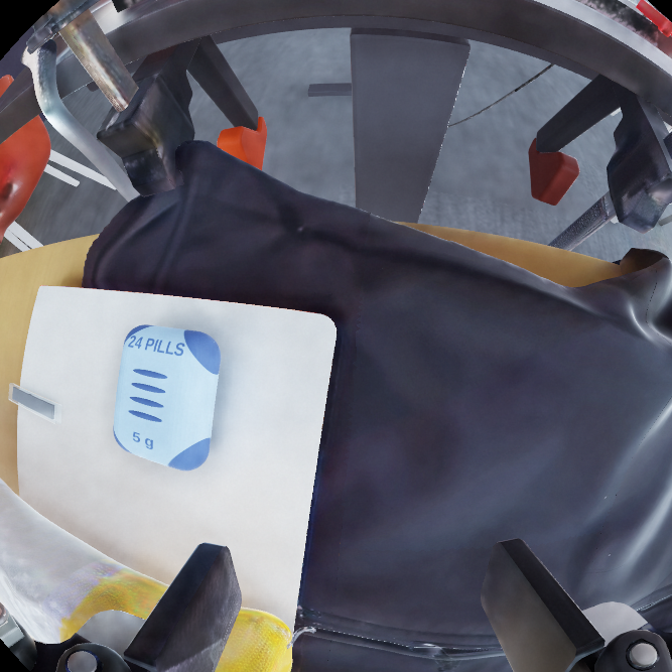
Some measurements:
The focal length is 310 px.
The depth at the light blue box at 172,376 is 3.8 inches.
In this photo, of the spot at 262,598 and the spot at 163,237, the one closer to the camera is the spot at 262,598.
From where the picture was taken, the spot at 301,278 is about 4.9 inches away.
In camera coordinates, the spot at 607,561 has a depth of 3.3 inches.
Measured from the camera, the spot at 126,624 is 1.1 inches away.
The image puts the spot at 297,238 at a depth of 5.0 inches.
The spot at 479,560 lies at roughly 3.9 inches from the camera.
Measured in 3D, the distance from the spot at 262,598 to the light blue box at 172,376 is 3.9 inches.
